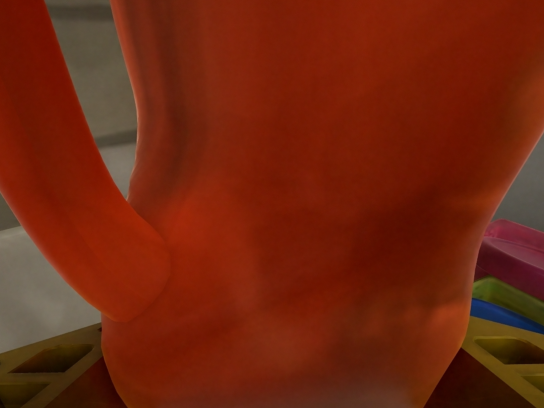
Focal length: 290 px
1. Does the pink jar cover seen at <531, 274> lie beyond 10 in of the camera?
no
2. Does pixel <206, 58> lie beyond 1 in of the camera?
yes
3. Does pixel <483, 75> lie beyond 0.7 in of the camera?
yes
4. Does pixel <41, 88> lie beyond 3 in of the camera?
no
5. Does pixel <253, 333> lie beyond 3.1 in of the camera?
no
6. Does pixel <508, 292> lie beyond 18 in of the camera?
no
